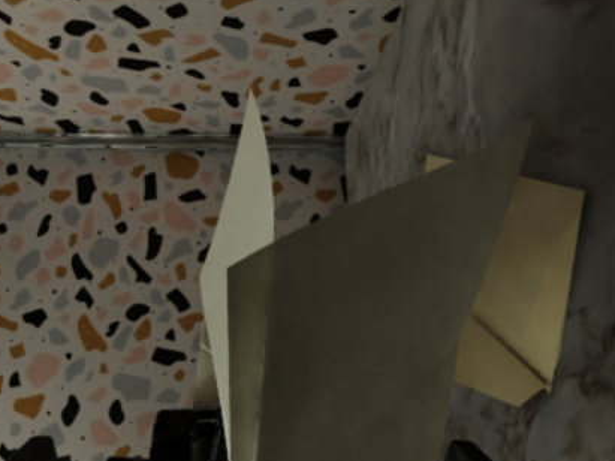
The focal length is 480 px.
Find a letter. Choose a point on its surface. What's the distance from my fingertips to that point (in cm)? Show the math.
Where the fingertips would meet: pixel (247, 458), depth ≈ 9.8 cm
Letter: pixel (350, 325), depth ≈ 12.2 cm
Ahead = object depth - fingertip depth = 12.2 - 9.8 = 2.4 cm
Right of the fingertips ≈ 2.6 cm
Down from the fingertips ≈ -2.2 cm
Distance = √(ahead² + right² + down²) = √(2.4² + 2.6² + (-2.2)²) = 4.2 cm
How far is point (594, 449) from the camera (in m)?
0.23
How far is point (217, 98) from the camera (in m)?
0.79
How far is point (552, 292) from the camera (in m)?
0.26
